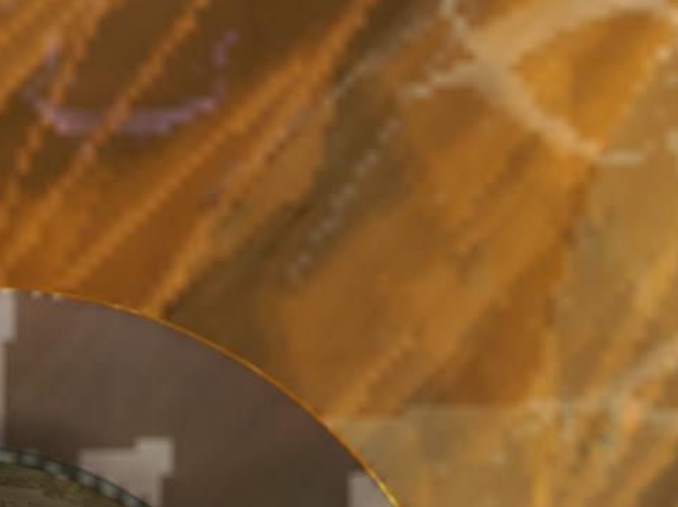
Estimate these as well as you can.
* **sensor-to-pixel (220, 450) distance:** 144 mm
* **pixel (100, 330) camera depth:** 151 mm
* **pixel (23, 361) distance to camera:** 149 mm
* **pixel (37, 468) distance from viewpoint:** 144 mm
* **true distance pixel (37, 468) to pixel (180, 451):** 15 mm
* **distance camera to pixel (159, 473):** 143 mm
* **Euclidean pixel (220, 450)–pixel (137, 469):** 9 mm
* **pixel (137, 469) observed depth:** 143 mm
